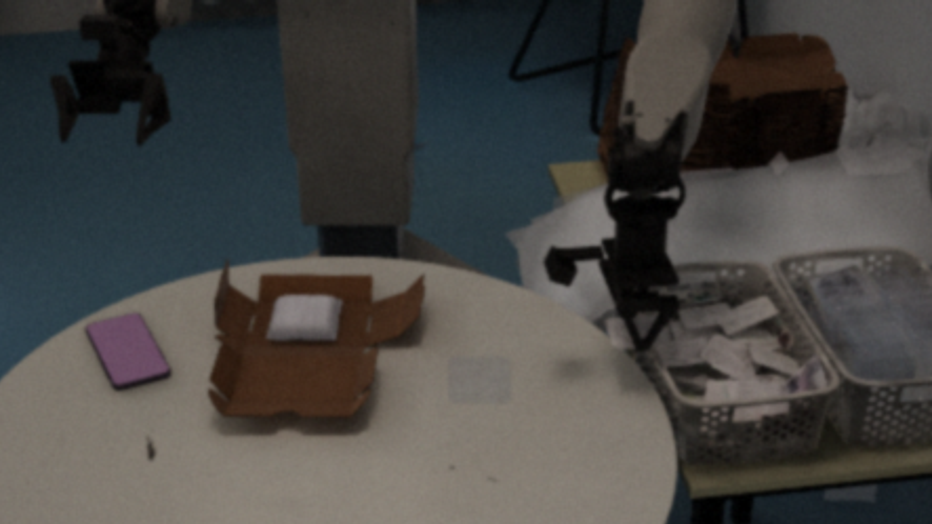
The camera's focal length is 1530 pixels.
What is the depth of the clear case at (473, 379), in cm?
177.7
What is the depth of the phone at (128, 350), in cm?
195.2
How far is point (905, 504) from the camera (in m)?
2.818
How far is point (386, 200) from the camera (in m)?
2.288
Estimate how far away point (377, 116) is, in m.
2.214
